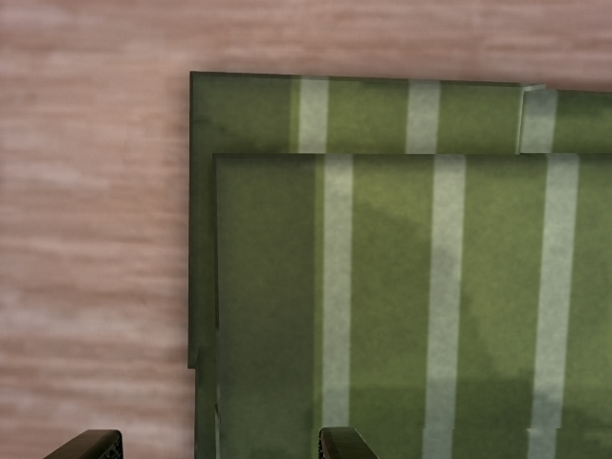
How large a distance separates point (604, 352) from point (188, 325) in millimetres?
102

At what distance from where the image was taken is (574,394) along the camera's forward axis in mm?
164

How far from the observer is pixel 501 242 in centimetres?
15.8

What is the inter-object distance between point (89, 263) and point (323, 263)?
60mm

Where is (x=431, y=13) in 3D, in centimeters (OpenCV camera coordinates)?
(3.0, -5.1, 15.9)

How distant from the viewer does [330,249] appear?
15.9 centimetres

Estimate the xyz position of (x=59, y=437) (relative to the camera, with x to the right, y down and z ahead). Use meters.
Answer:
(-0.065, 0.055, 0.178)

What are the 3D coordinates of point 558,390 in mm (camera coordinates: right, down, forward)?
(62, 39, 164)

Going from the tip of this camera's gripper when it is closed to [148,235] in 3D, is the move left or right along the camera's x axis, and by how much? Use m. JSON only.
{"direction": "left", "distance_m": 0.025}

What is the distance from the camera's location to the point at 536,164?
15.5 centimetres

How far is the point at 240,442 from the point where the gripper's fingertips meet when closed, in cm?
5.3

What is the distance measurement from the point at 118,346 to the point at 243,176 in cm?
5.7

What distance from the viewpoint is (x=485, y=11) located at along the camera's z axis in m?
0.159

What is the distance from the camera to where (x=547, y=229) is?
0.516 ft

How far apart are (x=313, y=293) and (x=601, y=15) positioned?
9.4cm

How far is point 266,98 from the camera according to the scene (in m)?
0.157

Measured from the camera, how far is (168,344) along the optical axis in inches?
6.81

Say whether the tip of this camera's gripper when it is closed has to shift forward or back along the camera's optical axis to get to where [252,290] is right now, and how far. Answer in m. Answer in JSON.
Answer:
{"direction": "forward", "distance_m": 0.045}

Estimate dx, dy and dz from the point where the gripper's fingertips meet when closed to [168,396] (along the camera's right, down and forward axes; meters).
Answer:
(-0.022, 0.001, 0.060)

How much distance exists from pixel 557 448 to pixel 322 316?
6.7cm

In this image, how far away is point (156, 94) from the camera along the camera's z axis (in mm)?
163

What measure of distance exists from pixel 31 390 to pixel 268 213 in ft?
0.263
